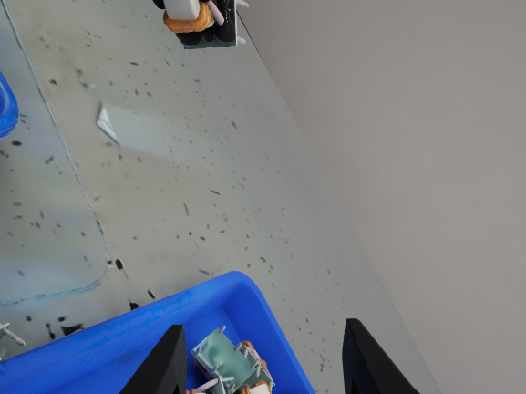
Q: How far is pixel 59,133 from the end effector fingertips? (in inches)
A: 11.4 inches.
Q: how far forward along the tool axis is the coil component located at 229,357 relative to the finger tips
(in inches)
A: 5.4 inches.
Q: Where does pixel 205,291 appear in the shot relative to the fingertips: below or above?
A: Above.
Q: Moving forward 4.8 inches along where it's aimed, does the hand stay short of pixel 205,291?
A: Yes.
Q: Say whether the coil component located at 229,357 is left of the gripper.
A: Yes.
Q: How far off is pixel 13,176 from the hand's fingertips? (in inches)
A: 9.5 inches.
